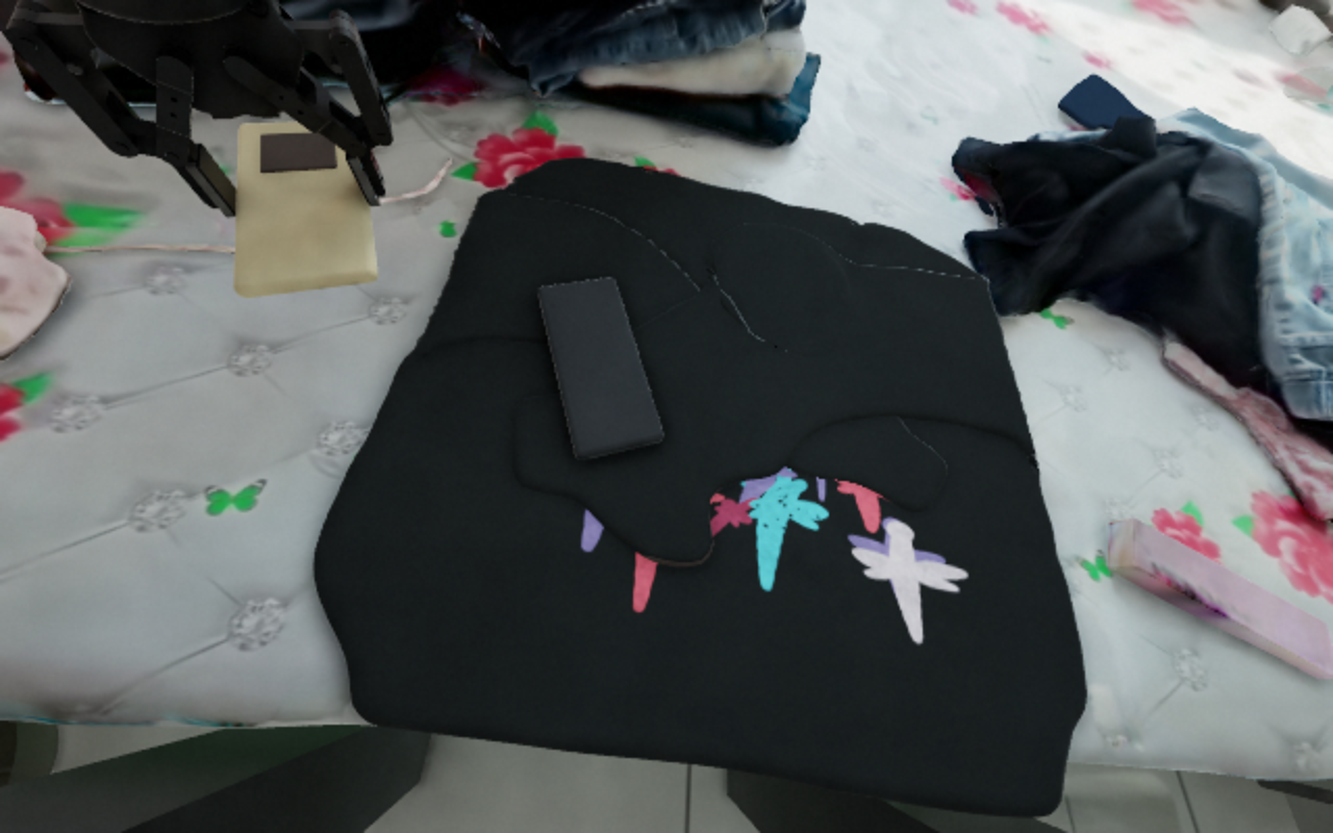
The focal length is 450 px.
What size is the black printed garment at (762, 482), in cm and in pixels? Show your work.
Physical size ≈ 56.3 cm
Opposite edges: (373, 425), (1051, 525)
Size in the image = √((1051 − 373)² + (525 − 425)²) = 685 px
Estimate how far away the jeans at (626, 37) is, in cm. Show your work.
Physical size ≈ 35.2 cm
Opposite edges: (498, 52), (803, 18)
Size in the image = √((803 − 498)² + (52 − 18)²) = 307 px
Distance = focal length × physical size ÷ size in the image = 450 × 35.2 ÷ 307 = 51.6 cm
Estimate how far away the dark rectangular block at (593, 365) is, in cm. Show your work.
Physical size ≈ 7.1 cm
Opposite edges: (556, 375), (638, 355)
Size in the image = √((638 − 556)² + (375 − 355)²) = 84 px
Distance = focal length × physical size ÷ size in the image = 450 × 7.1 ÷ 84 = 38.0 cm
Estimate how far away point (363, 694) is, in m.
0.27
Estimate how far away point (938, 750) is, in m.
0.30
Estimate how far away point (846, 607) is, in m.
0.34
